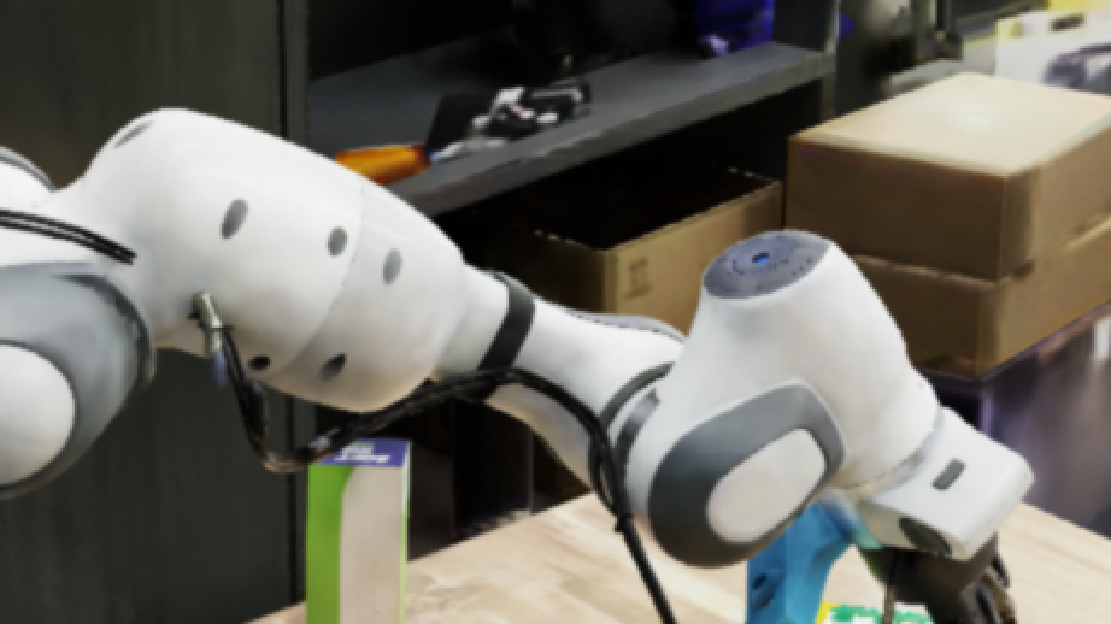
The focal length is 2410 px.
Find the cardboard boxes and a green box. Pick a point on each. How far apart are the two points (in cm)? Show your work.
Cardboard boxes: pixel (977, 184), depth ≈ 224.8 cm
Green box: pixel (341, 560), depth ≈ 147.4 cm
Offset across the image ≈ 49.9 cm
Depth offset = 224.8 - 147.4 = 77.4 cm
Straight-line distance = √(offset across the image² + depth offset²) = √(49.9² + 77.4²) = 92.1 cm
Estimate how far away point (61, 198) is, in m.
1.108
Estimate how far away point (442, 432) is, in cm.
232.5
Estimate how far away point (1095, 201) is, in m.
2.453
